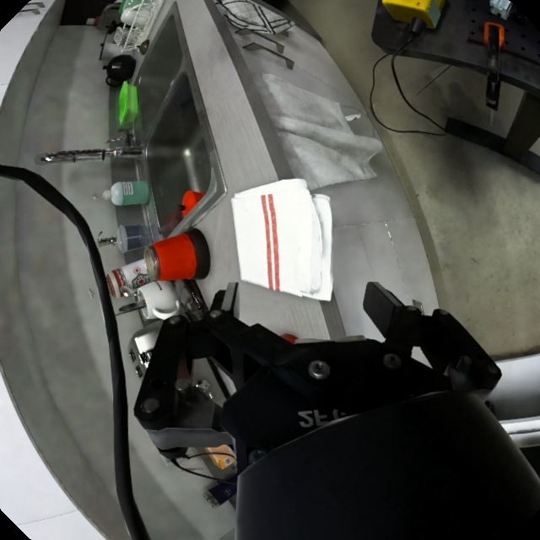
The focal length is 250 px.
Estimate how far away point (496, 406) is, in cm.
66.6
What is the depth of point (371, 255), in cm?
52.8
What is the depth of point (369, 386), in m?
0.072
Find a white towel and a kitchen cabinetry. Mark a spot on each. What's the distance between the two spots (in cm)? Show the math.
White towel: at (293, 262), depth ≈ 33.6 cm
Kitchen cabinetry: at (407, 245), depth ≈ 72.9 cm
Offset across the image ≈ 42.5 cm
Depth offset = 72.9 - 33.6 = 39.3 cm
Distance = sqrt(offset across the image^2 + depth offset^2) = sqrt(42.5^2 + 39.3^2) = 57.9 cm
